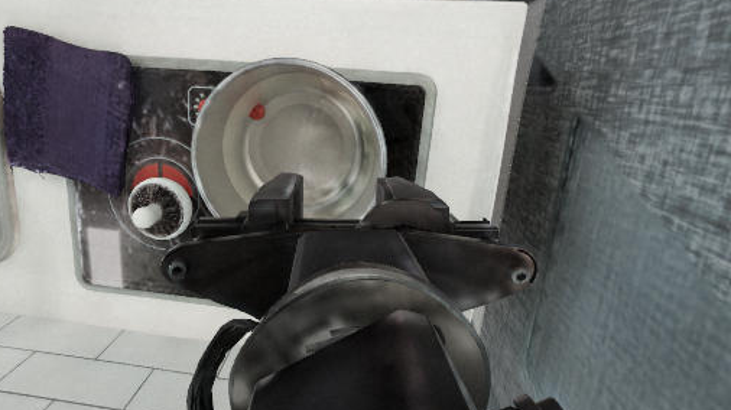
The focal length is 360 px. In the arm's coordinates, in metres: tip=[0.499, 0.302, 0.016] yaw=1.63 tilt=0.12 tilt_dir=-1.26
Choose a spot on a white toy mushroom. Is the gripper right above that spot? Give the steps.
White toy mushroom: pixel (162, 211)
Going straight down, the gripper lands at: (350, 159)
Error right in the picture ~ -0.131 m
Error up in the picture ~ -0.036 m
Picture right, in the arm's axes = (cos(yaw), sin(yaw)) = (cos(1.63), sin(1.63)) = (-0.059, 0.998)
Picture up, in the arm's axes = (-sin(yaw), cos(yaw)) = (-0.998, -0.059)
Move = error right * picture right + error up * picture up = -0.131 * (-0.059, 0.998) + (-0.036) * (-0.998, -0.059) = (0.044, -0.129) m
Goal = tip + move = (0.499, 0.302) + (0.044, -0.129) = (0.543, 0.173) m
Distance to move = sqrt(0.044**2 + (-0.129)**2) = 0.136 m
Lined up (within 0.02 m)? 0.136 >= 0.02, so no
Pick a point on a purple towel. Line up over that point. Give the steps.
Purple towel: pixel (85, 111)
Going straight down, the gripper lands at: (350, 159)
Error right in the picture ~ -0.193 m
Error up in the picture ~ 0.032 m
Picture right, in the arm's axes = (cos(yaw), sin(yaw)) = (cos(1.63), sin(1.63)) = (-0.059, 0.998)
Picture up, in the arm's axes = (-sin(yaw), cos(yaw)) = (-0.998, -0.059)
Move = error right * picture right + error up * picture up = -0.193 * (-0.059, 0.998) + 0.032 * (-0.998, -0.059) = (-0.021, -0.195) m
Goal = tip + move = (0.499, 0.302) + (-0.021, -0.195) = (0.478, 0.107) m
Distance to move = sqrt((-0.021)**2 + (-0.195)**2) = 0.196 m
Lined up to begin with (within 0.02 m)? 0.196 >= 0.02, so no
